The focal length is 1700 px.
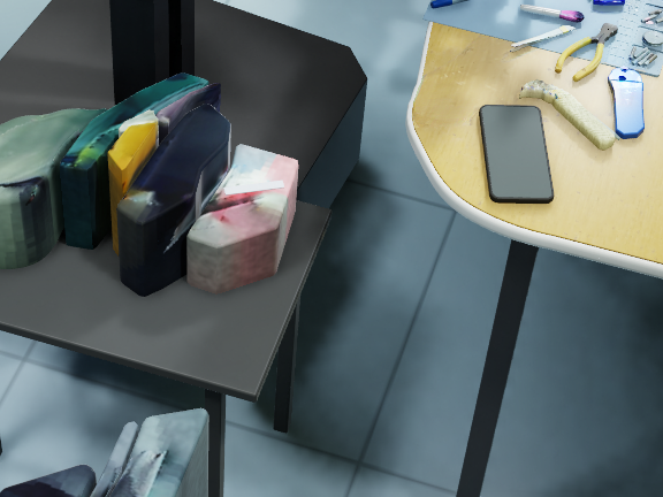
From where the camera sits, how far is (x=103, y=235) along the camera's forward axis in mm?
2446

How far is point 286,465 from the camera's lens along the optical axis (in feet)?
9.152

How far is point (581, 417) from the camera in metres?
2.890

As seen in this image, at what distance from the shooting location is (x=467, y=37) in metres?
2.216

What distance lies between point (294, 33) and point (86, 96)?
0.407 meters

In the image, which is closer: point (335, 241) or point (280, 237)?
point (280, 237)

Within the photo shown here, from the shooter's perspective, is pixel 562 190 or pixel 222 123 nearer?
pixel 562 190

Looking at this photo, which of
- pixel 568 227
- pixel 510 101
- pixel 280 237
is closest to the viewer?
pixel 568 227

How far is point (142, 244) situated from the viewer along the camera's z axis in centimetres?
230.1

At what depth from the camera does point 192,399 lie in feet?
9.394

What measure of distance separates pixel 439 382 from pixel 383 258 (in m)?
0.289

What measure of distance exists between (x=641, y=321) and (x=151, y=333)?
105.5cm

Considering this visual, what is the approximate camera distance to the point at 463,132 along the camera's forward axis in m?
2.102

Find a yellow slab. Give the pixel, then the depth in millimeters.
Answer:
[124, 170], 2274 millimeters

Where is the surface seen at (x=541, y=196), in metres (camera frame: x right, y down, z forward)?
(0.250, -0.062, 2.026)

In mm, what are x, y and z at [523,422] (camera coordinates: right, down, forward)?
(323, 294, 2874)

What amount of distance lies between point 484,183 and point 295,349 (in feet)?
2.332

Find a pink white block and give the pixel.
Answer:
(229,254)

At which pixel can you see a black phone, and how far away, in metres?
(518, 181), 2.040 metres

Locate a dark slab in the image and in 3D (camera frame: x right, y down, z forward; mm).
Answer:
(162, 255), at (-233, 10, 2345)

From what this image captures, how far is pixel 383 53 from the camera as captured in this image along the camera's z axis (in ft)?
11.313

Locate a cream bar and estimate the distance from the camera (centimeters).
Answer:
[586, 123], 210.1 centimeters
